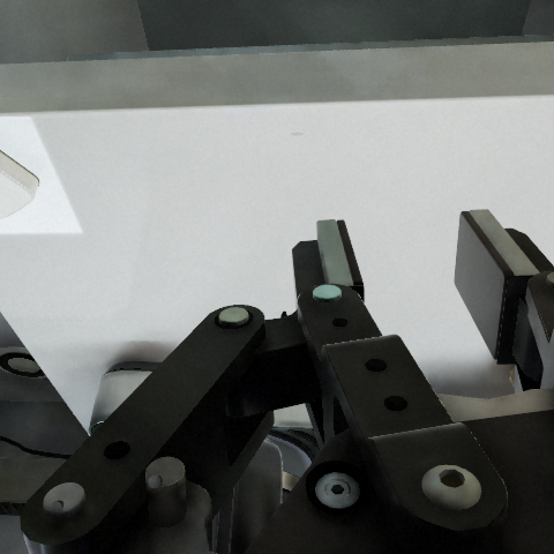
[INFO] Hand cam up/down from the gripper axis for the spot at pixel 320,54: up
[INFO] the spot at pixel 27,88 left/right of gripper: left
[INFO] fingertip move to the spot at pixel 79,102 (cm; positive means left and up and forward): [+12.5, +0.2, +15.8]
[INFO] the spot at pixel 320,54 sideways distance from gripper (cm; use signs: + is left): +1.0
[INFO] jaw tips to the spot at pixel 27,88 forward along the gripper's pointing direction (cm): 17.0
